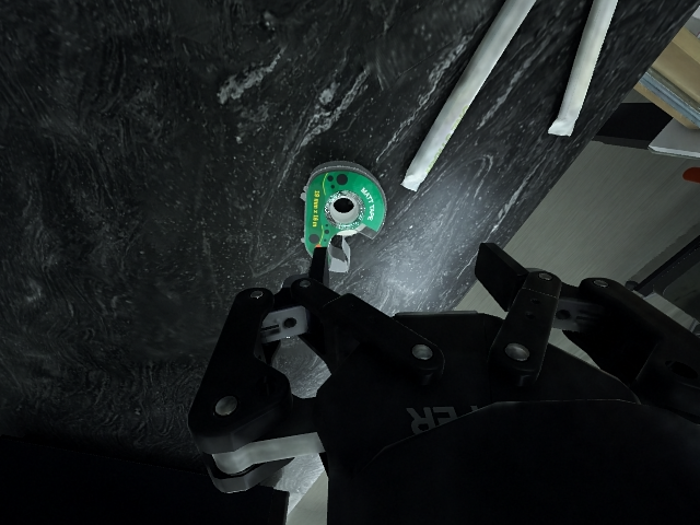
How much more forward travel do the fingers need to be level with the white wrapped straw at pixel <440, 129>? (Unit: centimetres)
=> About 8 cm.
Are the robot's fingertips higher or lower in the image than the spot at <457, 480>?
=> Higher.
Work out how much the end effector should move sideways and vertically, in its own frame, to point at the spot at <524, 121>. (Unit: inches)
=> Right 5 in, up 3 in.
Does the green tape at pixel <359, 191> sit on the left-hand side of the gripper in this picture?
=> Yes.
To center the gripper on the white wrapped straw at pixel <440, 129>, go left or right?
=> Right.
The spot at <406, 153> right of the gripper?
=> Yes.
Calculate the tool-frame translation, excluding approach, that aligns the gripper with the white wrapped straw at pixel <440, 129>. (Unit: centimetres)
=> Right 4 cm, up 6 cm.
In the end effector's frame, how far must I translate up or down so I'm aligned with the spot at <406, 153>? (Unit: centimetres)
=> Up 4 cm.
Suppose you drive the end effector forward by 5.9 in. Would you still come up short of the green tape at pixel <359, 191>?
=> No.
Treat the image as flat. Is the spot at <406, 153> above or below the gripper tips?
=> Above.
